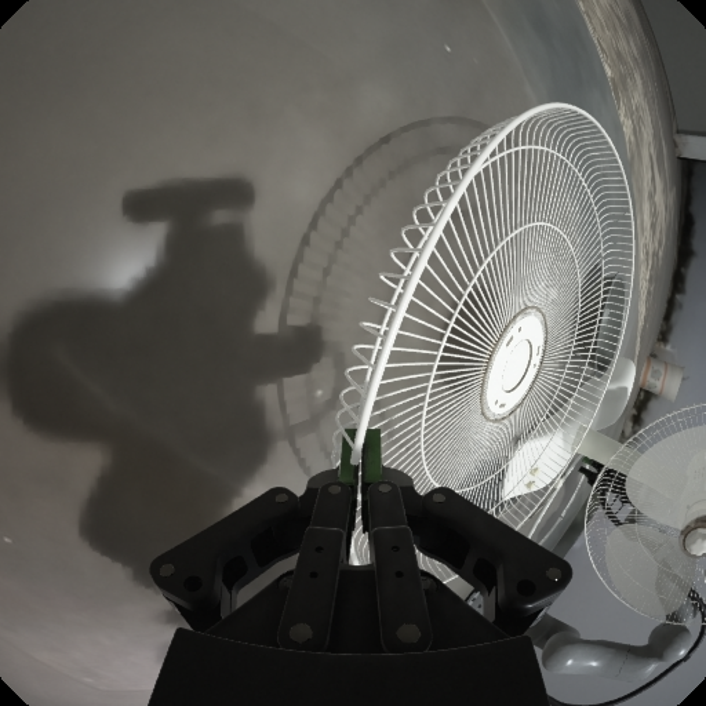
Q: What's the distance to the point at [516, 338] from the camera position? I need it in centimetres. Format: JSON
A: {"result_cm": 27.7}
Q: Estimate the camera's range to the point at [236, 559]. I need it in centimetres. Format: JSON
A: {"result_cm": 9.8}
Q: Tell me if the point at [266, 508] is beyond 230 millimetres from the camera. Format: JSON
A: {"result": false}
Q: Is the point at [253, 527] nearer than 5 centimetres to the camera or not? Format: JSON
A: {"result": false}
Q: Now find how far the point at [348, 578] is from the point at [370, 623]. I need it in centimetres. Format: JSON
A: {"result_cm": 1.6}
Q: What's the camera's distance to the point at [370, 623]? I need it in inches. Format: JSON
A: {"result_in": 2.5}
